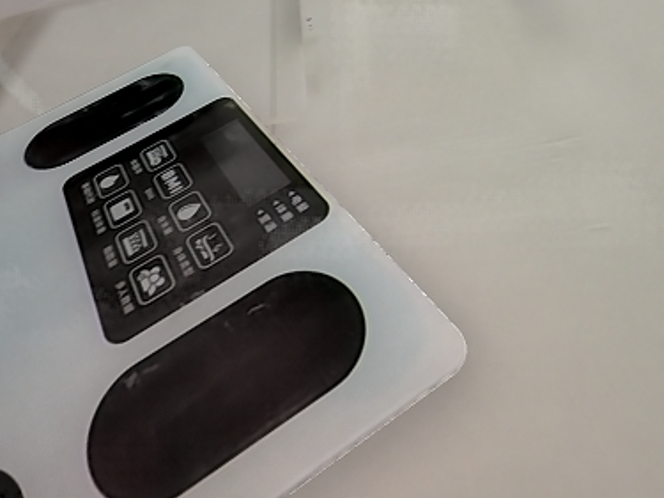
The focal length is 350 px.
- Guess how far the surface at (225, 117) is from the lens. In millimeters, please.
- ~189 millimeters.
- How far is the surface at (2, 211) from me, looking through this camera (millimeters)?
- ~173 millimeters.
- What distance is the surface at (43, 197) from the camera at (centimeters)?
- ~17 centimeters.
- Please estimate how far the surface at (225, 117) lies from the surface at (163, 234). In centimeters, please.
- ~8 centimeters.
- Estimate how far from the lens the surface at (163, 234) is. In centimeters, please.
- ~15 centimeters.
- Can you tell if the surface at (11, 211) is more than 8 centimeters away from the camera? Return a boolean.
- True
